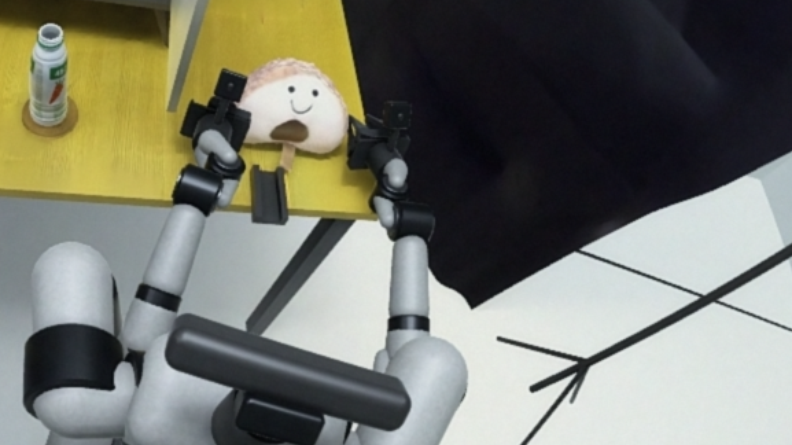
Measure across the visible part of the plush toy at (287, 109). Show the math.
True span ≈ 17.4 cm
Edges: (265, 64), (308, 151)
Span in pixels = √((308 − 265)² + (151 − 64)²) = 97 px
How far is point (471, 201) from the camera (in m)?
1.84
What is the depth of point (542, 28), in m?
1.50
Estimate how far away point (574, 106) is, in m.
1.50
